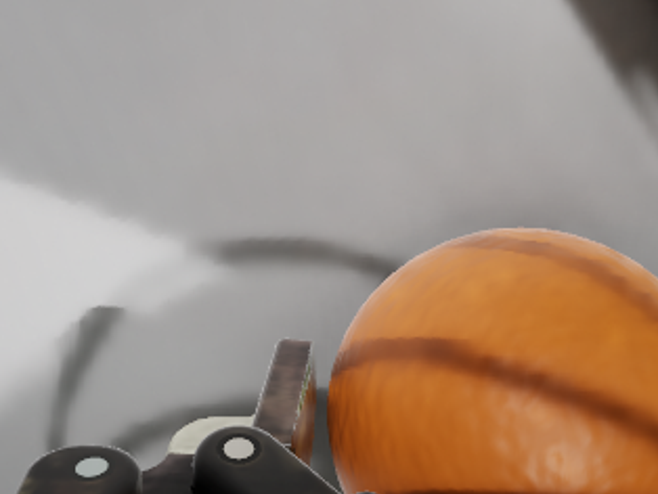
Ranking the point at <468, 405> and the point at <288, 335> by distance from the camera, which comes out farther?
the point at <288, 335>
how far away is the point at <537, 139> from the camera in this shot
17.3 centimeters
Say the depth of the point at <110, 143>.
17.8 centimeters
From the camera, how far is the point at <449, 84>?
17.1 centimeters
